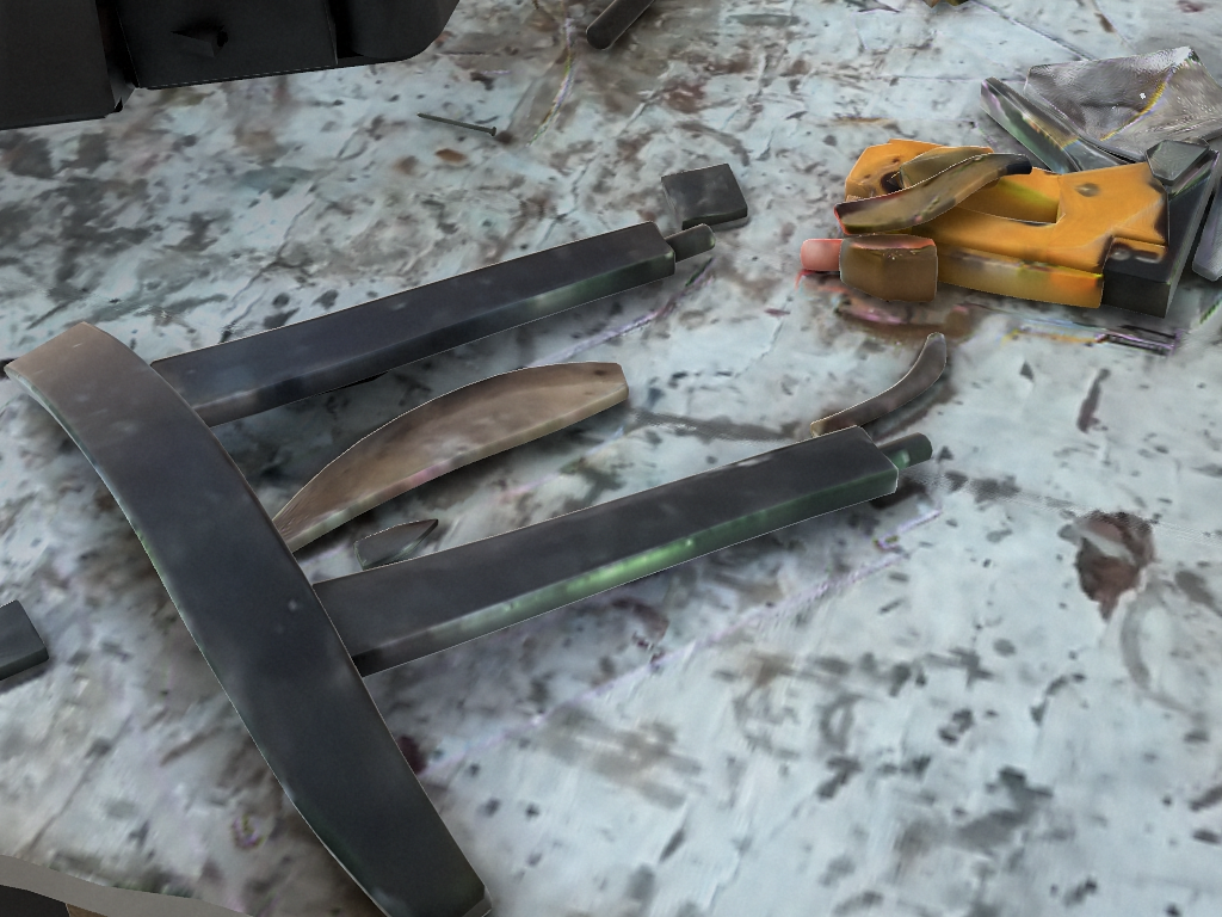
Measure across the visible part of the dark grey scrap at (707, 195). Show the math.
Actual size ≈ 3.8 cm
Endpoints: (668, 204), (740, 189)
Size in the image = √((740 - 668)² + (204 - 189)²) = 74 px
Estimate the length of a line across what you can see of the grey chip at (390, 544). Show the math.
Actual size ≈ 3.9 cm
Endpoints: (356, 558), (436, 526)
Size in the image = √((436 - 356)² + (558 - 526)²) = 86 px
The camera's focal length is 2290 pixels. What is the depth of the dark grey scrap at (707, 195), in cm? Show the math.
Distance from the camera = focal length × actual size / size in the image = 2290 × 3.8 / 74 = 117.6 cm
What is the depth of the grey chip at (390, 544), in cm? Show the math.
Distance from the camera = focal length × actual size / size in the image = 2290 × 3.9 / 86 = 103.8 cm
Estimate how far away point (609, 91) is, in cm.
125.1
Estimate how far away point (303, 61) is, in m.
1.146
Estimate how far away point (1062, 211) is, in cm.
112.4
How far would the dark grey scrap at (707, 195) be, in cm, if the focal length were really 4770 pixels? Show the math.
Distance from the camera = focal length × actual size / size in the image = 4770 × 3.8 / 74 = 244.9 cm
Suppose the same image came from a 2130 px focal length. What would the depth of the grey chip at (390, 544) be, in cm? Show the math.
Distance from the camera = focal length × actual size / size in the image = 2130 × 3.9 / 86 = 96.6 cm
